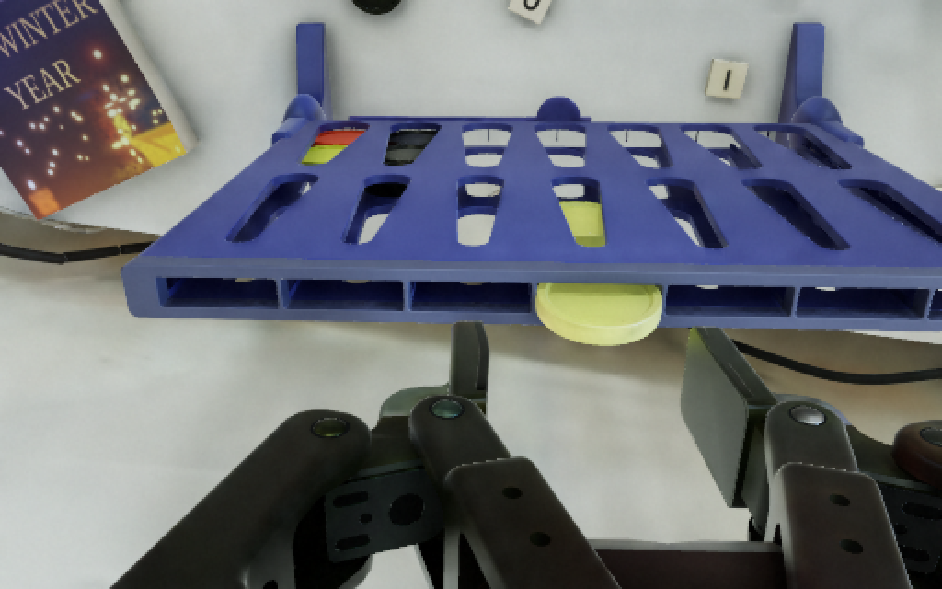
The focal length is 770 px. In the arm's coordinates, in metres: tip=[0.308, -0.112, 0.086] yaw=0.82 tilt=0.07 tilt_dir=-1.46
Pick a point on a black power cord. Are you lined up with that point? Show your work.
Black power cord: at (913, 374)
Going straight down, the gripper lands at: (569, 283)
Error right in the picture: about 0.238 m
Error up in the picture: about -0.148 m
Picture right, in the arm's axes = (cos(yaw), sin(yaw)) = (cos(0.82), sin(0.82)) = (0.682, 0.731)
Picture up, in the arm's axes = (-sin(yaw), cos(yaw)) = (-0.731, 0.682)
Move = error right * picture right + error up * picture up = 0.238 * (0.682, 0.731) + (-0.148) * (-0.731, 0.682) = (0.271, 0.073) m
Target = tip + move = (0.308, -0.112) + (0.271, 0.073) = (0.579, -0.039) m
Length of the move = sqrt(0.271^2 + 0.073^2) = 0.281 m
Lined up (within 0.02 m)? 0.281 >= 0.02, so no
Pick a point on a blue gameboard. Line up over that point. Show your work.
Blue gameboard: at (841, 219)
Going straight down, the gripper lands at: (569, 283)
Error right in the picture: about 0.088 m
Error up in the picture: about 0.008 m
Picture right, in the arm's axes = (cos(yaw), sin(yaw)) = (cos(0.82), sin(0.82)) = (0.682, 0.731)
Picture up, in the arm's axes = (-sin(yaw), cos(yaw)) = (-0.731, 0.682)
Move = error right * picture right + error up * picture up = 0.088 * (0.682, 0.731) + 0.008 * (-0.731, 0.682) = (0.054, 0.070) m
Target = tip + move = (0.308, -0.112) + (0.054, 0.070) = (0.362, -0.042) m
Length of the move = sqrt(0.054^2 + 0.070^2) = 0.088 m
Lined up already (within 0.02 m)? 0.088 >= 0.02, so no
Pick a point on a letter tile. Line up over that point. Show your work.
Letter tile: at (723, 78)
Going straight down, the gripper lands at: (569, 283)
Error right in the picture: about 0.098 m
Error up in the picture: about 0.023 m
Picture right, in the arm's axes = (cos(yaw), sin(yaw)) = (cos(0.82), sin(0.82)) = (0.682, 0.731)
Picture up, in the arm's axes = (-sin(yaw), cos(yaw)) = (-0.731, 0.682)
Move = error right * picture right + error up * picture up = 0.098 * (0.682, 0.731) + 0.023 * (-0.731, 0.682) = (0.050, 0.087) m
Target = tip + move = (0.308, -0.112) + (0.050, 0.087) = (0.358, -0.025) m
Length of the move = sqrt(0.050^2 + 0.087^2) = 0.100 m
Lined up already (within 0.02 m)? 0.100 >= 0.02, so no
